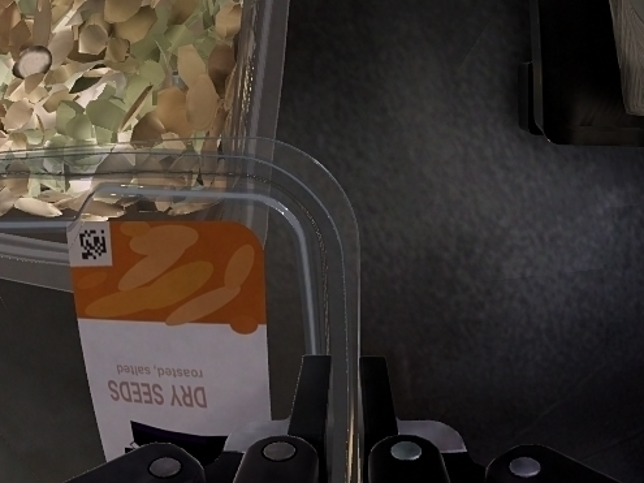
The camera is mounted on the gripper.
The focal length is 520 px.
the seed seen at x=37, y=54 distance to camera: 14.7 centimetres.
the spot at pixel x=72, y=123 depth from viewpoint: 16.5 centimetres.
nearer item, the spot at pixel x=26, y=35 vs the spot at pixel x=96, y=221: The spot at pixel x=96, y=221.
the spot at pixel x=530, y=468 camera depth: 6.9 centimetres.
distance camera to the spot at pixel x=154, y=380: 12.5 centimetres.
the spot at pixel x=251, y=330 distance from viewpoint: 11.9 centimetres.
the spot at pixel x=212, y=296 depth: 11.8 centimetres.
